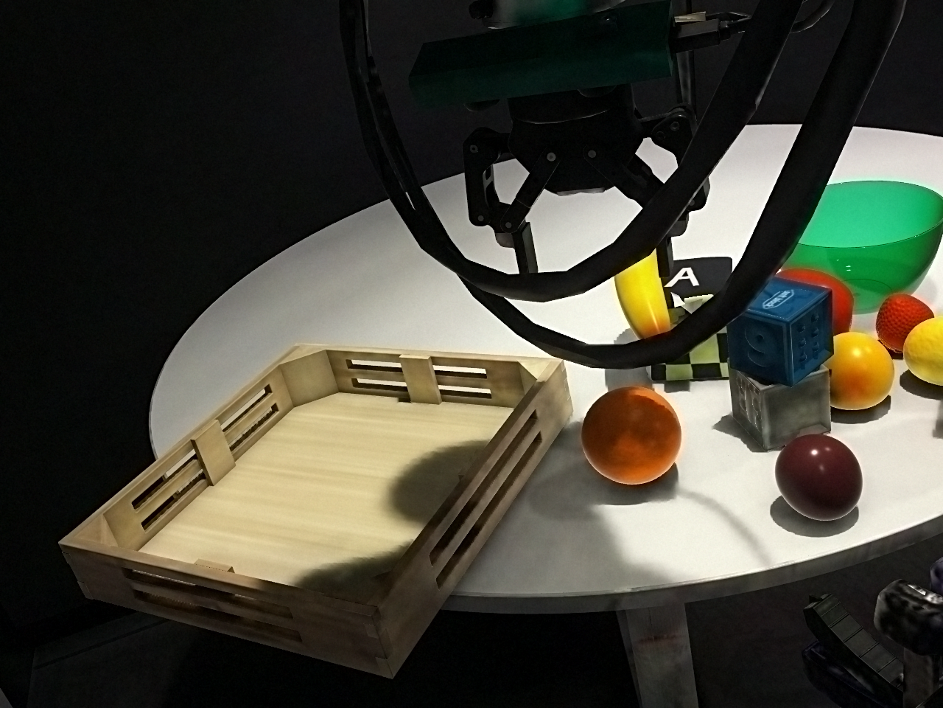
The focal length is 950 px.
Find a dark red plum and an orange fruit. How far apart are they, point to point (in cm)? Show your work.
Dark red plum: at (809, 487), depth ≈ 59.8 cm
Orange fruit: at (617, 437), depth ≈ 66.1 cm
Difference in the image plane ≈ 11.5 cm
Depth difference = 66.1 − 59.8 = 6.3 cm
Distance = √(difference in the image plane² + depth difference²) = √(11.5² + 6.3²) = 13.1 cm
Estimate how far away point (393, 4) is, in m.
1.51
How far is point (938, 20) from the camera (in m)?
1.78
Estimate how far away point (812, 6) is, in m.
1.69
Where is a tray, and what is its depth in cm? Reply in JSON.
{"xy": [269, 523], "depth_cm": 74.3}
